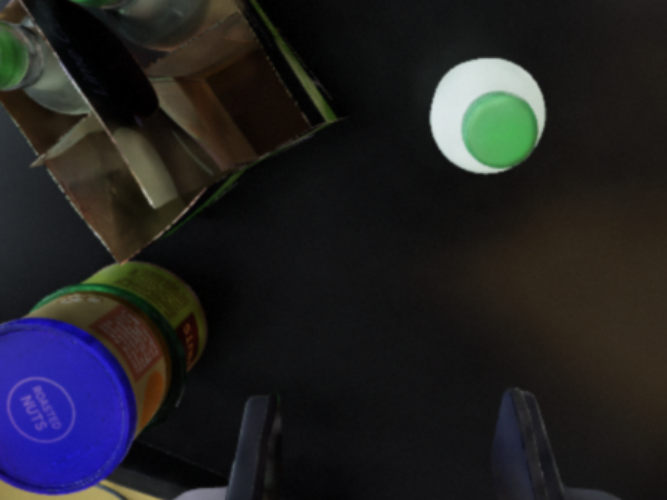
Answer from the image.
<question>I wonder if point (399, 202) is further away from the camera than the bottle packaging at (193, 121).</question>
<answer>yep</answer>
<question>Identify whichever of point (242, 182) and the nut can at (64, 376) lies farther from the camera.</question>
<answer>point (242, 182)</answer>
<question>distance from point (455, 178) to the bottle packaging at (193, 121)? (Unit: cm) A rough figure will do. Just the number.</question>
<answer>15</answer>
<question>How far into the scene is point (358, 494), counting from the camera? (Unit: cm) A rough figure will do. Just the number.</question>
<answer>48</answer>
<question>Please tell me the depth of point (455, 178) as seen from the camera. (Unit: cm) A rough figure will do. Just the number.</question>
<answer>42</answer>
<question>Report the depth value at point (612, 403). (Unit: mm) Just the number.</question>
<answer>439</answer>
